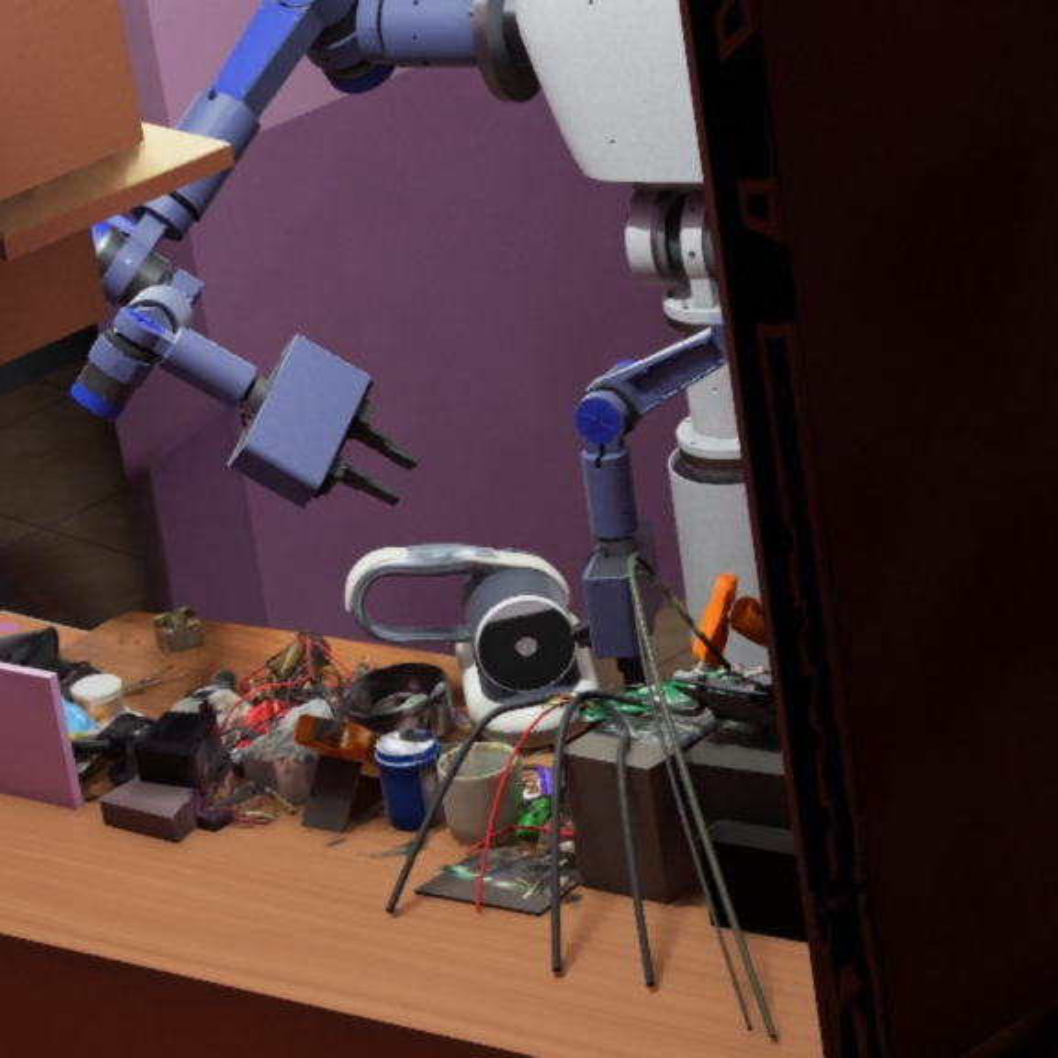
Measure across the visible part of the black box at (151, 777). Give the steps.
Actual size ~ 13.7 cm
Opposite edges: (99, 800), (224, 746)
Apparent size = sqrt((224 - 99)**2 + (800 - 746)**2) = 136 px
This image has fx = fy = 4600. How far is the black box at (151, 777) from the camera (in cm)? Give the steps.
Distance = focal length * actual size / apparent size = 4600 * 13.7 / 136 = 463.4 cm
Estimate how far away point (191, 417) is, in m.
5.971
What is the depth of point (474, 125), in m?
6.064
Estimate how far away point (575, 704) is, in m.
4.298
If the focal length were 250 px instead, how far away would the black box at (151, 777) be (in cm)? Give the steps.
Distance = focal length * actual size / apparent size = 250 * 13.7 / 136 = 25.2 cm
